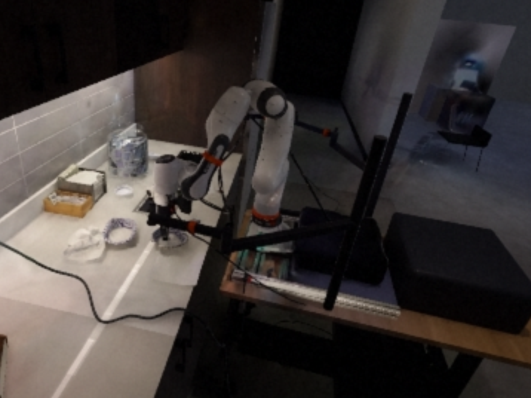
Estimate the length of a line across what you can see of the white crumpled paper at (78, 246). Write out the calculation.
Real size ~ 14.8 cm
Edges: (64, 251), (103, 238)
Size in pixels = sqrt((103 - 64)**2 + (251 - 238)**2) = 41 px
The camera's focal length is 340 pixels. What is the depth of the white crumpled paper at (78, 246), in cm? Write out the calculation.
Distance from the camera = focal length * real size / size in pixels = 340 * 14.8 / 41 = 122.7 cm
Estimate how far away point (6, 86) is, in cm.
79.3
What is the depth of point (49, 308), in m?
1.067
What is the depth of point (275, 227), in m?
1.468
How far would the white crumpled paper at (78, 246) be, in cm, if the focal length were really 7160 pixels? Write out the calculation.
Distance from the camera = focal length * real size / size in pixels = 7160 * 14.8 / 41 = 2584.6 cm
